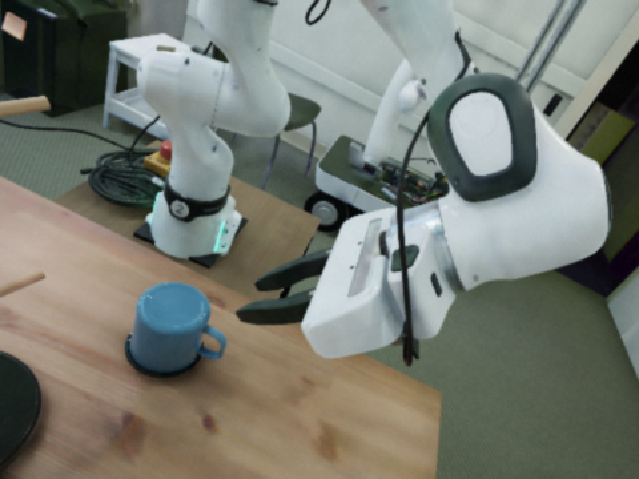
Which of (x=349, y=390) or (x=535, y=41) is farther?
(x=535, y=41)

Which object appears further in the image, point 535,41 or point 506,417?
point 535,41

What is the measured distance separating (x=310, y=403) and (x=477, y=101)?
1.398 feet

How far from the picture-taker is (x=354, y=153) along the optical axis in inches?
82.45

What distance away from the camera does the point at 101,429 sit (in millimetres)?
479

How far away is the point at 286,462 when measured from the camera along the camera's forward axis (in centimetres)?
51.1

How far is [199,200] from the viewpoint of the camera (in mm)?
862

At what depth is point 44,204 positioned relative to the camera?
2.290ft

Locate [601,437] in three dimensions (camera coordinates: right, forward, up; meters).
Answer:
(1.195, 1.761, -0.840)

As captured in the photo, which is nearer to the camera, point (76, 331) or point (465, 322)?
point (76, 331)

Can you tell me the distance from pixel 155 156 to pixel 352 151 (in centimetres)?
117.7

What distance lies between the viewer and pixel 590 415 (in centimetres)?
184.0

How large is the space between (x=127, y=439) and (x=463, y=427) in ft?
4.584

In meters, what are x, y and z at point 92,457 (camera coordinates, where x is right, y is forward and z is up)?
(-0.222, 0.456, -0.215)

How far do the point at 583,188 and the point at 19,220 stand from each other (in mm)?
708

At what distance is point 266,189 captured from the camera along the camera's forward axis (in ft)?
7.701

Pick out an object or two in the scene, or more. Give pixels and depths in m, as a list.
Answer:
- dark chair (301, 116): 2.175 m
- blue mug (173, 342): 0.509 m

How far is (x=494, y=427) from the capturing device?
63.54 inches
